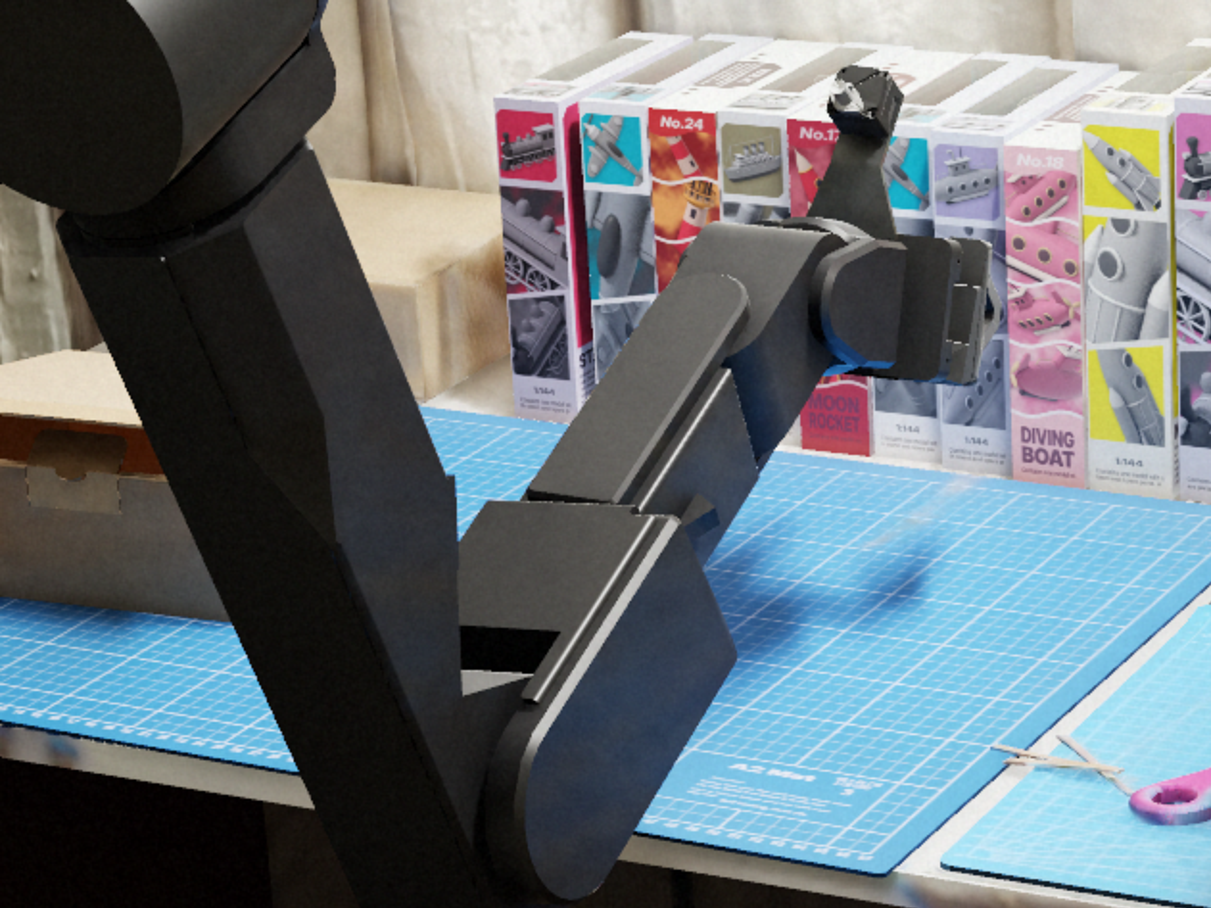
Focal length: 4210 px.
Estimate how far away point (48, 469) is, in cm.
201.8
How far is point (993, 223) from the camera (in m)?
2.113
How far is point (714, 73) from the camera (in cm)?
225.2
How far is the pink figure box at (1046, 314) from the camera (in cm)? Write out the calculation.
Actual size ≈ 19.4 cm
Edge pixels: (1027, 481), (1071, 102)
Size in the image = sqrt((1071 - 1027)^2 + (481 - 102)^2) = 382 px
Depth = focal length * actual size / size in the image = 4210 * 19.4 / 382 = 213.8 cm
